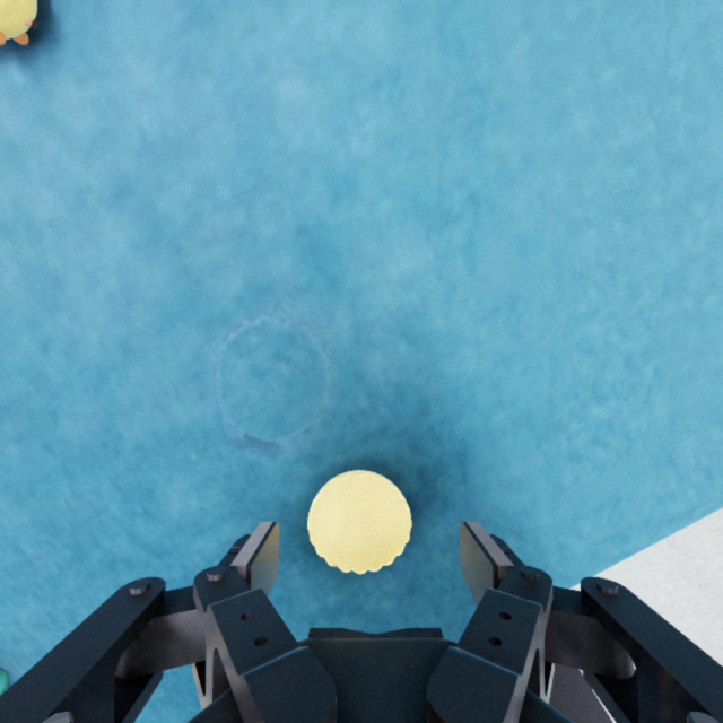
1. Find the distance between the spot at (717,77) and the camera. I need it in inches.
6.6 in
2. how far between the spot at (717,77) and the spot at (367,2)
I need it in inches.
6.5 in
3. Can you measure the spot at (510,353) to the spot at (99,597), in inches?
9.9 in
